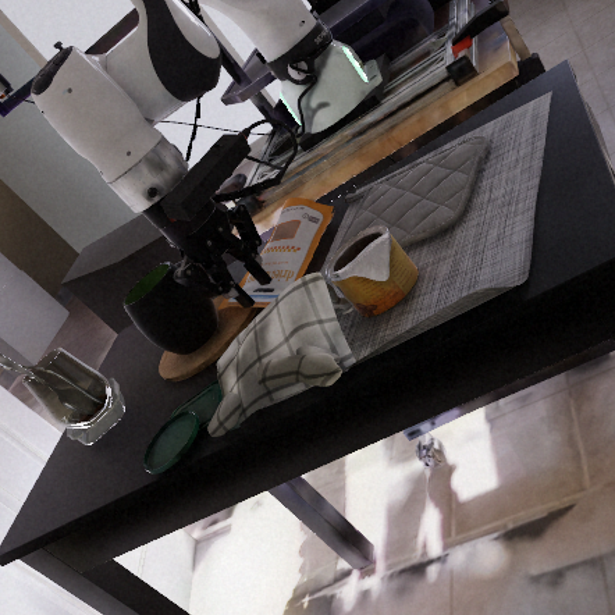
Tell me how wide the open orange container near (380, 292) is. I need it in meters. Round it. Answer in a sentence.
The open orange container near (380, 292) is approximately 0.08 metres in width.
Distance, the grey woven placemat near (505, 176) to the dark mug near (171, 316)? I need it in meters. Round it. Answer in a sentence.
The segment joining the grey woven placemat near (505, 176) and the dark mug near (171, 316) has a length of 0.47 metres.
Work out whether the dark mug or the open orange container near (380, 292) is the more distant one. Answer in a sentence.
Ranking the dark mug and the open orange container near (380, 292) by depth, the farther comes out as the dark mug.
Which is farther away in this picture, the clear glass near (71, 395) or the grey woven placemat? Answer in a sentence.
When the clear glass near (71, 395) and the grey woven placemat are compared by camera distance, the farther is the clear glass.
